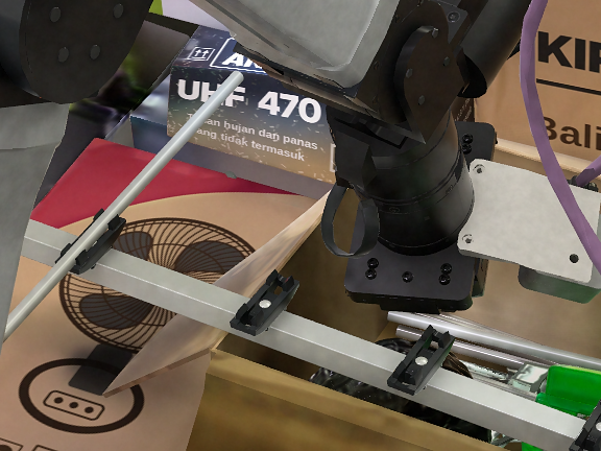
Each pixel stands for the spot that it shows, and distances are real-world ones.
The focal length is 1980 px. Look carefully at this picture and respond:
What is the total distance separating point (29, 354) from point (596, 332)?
335 mm

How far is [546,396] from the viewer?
1089 millimetres

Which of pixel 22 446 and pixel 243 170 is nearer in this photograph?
pixel 22 446

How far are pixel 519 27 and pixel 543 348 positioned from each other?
26.1cm

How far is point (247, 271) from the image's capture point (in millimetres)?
1073

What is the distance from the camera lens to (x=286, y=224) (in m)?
1.274

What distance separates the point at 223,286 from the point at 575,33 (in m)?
0.251

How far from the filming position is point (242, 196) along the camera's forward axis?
4.253ft

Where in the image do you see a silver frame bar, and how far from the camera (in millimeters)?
(248,315), 972 millimeters

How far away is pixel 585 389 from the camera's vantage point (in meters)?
1.079

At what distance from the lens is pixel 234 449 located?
0.974 meters

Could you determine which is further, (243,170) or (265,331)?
(243,170)

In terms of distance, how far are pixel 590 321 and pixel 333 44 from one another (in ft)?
1.278

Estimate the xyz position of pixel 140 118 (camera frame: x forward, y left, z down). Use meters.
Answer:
(1.323, 0.107, -0.071)

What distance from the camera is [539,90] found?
1174 mm

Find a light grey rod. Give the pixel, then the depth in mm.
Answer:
(101,228), 1014 mm

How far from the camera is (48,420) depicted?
1137mm

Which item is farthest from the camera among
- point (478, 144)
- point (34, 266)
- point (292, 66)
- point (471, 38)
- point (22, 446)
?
point (34, 266)

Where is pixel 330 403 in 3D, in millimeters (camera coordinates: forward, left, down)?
(954, -14, 86)
